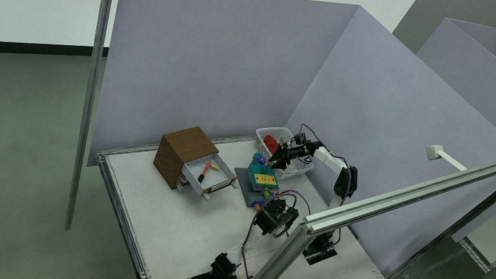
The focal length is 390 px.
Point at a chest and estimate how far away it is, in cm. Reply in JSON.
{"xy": [190, 161], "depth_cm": 180.5}
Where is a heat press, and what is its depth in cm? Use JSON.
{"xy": [243, 175], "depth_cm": 211.5}
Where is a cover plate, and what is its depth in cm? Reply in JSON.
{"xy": [265, 181], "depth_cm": 196.7}
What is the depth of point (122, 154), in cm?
190.5
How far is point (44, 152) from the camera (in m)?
2.64
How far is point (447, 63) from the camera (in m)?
2.52
